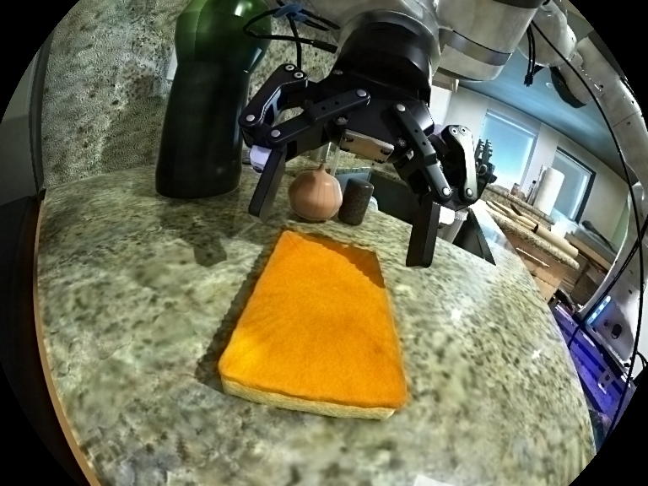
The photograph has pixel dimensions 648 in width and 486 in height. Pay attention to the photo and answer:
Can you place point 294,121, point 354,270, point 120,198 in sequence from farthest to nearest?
point 120,198 > point 354,270 > point 294,121

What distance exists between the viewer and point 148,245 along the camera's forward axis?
137mm

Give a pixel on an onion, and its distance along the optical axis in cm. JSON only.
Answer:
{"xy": [325, 197], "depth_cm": 22.0}

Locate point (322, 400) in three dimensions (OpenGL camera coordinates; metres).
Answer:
(0.000, -0.053, -0.068)

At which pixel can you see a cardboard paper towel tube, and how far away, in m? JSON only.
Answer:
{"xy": [541, 233], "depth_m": 0.764}

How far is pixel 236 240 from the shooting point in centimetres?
17.5

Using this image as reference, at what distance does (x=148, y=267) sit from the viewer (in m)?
0.119

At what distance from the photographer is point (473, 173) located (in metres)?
0.127

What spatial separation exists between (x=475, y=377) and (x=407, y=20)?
24.3 cm

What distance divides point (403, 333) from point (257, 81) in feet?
1.677

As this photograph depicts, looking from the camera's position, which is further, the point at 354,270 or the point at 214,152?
the point at 214,152

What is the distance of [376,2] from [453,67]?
0.408ft

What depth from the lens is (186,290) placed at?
115mm

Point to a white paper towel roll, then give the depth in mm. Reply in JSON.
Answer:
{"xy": [548, 187], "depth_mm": 935}

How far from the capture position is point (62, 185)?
172 millimetres

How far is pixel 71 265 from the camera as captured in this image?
0.299 feet

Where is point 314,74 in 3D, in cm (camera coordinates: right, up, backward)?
(-2.6, 45.2, -52.7)

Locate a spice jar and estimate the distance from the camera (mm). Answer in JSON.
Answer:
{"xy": [351, 196], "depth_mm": 239}

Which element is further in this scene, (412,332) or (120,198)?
(120,198)

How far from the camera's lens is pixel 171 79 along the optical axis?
255mm

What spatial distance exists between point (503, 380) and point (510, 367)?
0.018 metres
